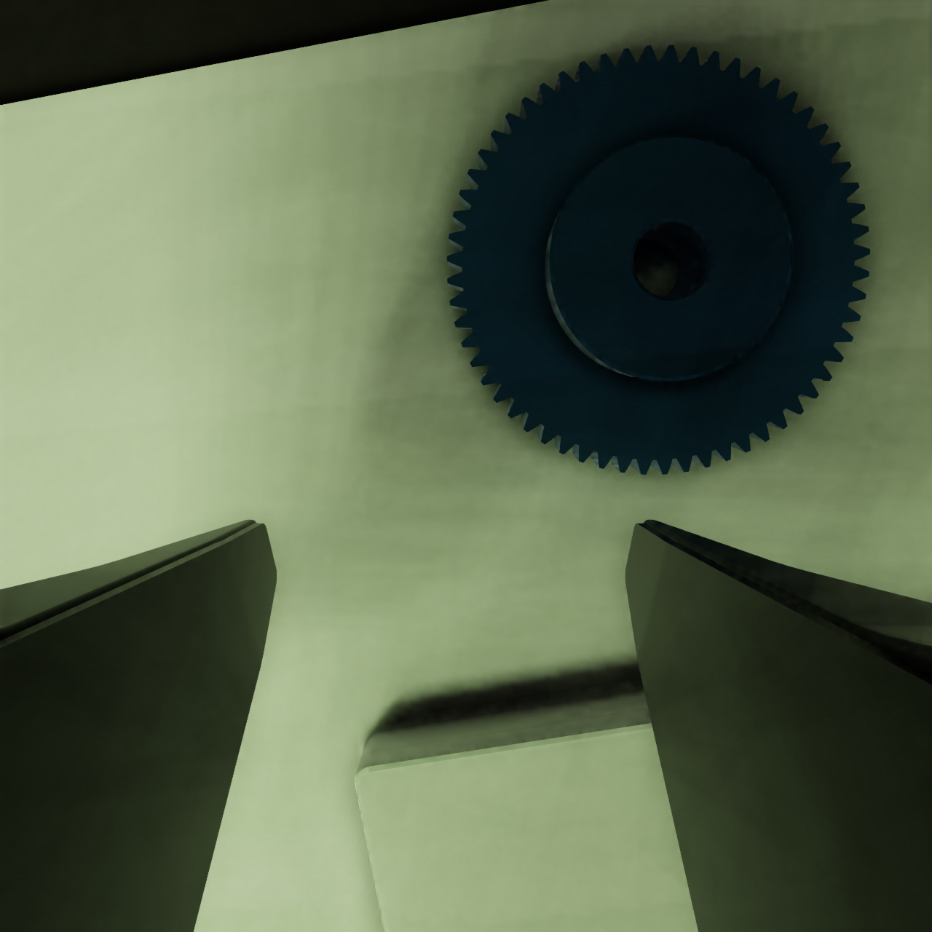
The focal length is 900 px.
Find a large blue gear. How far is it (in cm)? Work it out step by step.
Location: (587, 204)
Edge pixels: (447, 259), (857, 259)
Apparent span = 857 − 447 = 410 px
Actual span ≈ 6.1 cm
Depth = focal length × actual span / apparent span = 900 × 6.1 / 410 = 13.4 cm
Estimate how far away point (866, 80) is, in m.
0.140
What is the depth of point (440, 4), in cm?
14.6
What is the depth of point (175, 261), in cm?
14.6
